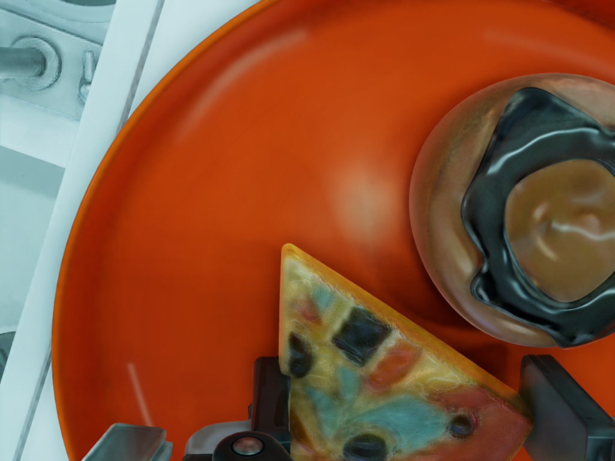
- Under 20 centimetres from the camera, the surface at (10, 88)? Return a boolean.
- False
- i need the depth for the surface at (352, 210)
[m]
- Estimated at 0.164 metres.
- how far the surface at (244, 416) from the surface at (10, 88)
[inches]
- About 16.1 inches, straight-line.
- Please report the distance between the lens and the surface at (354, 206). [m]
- Its depth is about 0.163 metres.
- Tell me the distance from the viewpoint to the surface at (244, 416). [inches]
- Estimated at 6.9 inches.
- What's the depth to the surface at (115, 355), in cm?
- 16.9 centimetres from the camera.
